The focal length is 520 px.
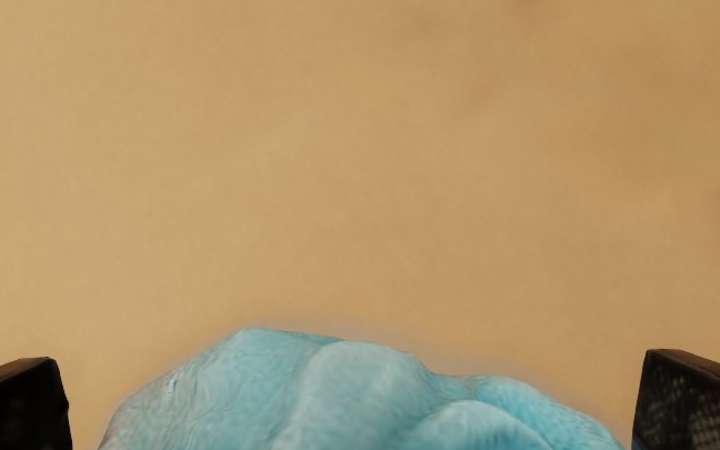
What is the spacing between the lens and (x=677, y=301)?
0.14 metres

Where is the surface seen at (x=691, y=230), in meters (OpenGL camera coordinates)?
(0.093, -0.002, -0.143)

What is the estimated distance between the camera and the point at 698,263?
0.14 meters

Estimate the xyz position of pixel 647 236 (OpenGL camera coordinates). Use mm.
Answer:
(80, -3, -143)

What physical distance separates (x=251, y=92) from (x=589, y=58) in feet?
0.32

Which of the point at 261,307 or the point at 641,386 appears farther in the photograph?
the point at 261,307

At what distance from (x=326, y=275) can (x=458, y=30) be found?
0.261 feet

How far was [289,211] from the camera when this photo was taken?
14.3 cm

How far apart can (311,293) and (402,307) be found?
2.5 centimetres

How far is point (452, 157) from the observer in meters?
0.14

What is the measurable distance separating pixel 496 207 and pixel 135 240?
3.93 inches

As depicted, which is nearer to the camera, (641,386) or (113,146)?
(641,386)

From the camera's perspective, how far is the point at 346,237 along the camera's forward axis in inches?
5.59

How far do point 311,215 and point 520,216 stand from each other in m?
0.06

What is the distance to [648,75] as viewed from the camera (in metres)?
0.15

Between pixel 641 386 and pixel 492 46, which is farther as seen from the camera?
pixel 492 46

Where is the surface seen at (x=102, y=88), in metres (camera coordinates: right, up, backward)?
(-0.072, 0.038, -0.147)

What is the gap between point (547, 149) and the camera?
14.6 cm

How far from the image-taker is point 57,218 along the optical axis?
14.2 centimetres

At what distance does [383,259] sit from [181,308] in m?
0.06

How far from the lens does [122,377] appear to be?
0.450 feet
